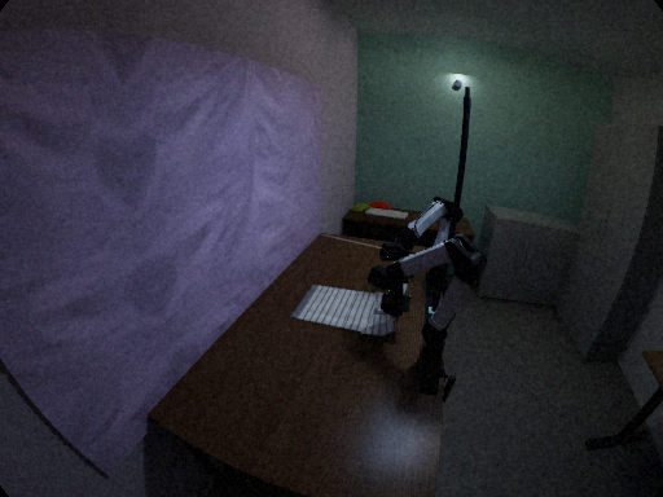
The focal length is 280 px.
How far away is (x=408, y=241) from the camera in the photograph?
1107 mm

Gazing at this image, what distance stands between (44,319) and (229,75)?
0.906 meters

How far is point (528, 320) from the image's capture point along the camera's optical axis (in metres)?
2.119

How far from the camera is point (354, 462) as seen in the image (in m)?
0.566

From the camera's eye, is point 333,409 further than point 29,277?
Yes

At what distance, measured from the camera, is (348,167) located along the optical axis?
258.4cm

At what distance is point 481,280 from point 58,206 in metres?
2.863

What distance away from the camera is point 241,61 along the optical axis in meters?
0.837

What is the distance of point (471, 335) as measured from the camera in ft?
6.599

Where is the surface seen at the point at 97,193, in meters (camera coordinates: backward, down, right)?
(-0.464, -0.122, -0.519)

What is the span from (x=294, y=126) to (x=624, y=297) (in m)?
2.545

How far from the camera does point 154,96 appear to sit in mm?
550

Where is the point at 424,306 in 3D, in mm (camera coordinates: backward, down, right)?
(-1205, 260, 418)

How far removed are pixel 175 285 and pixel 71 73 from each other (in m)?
0.646

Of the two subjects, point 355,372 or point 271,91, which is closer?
point 355,372

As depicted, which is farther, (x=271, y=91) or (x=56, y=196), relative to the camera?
(x=271, y=91)

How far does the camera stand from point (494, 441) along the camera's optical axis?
3.738 feet
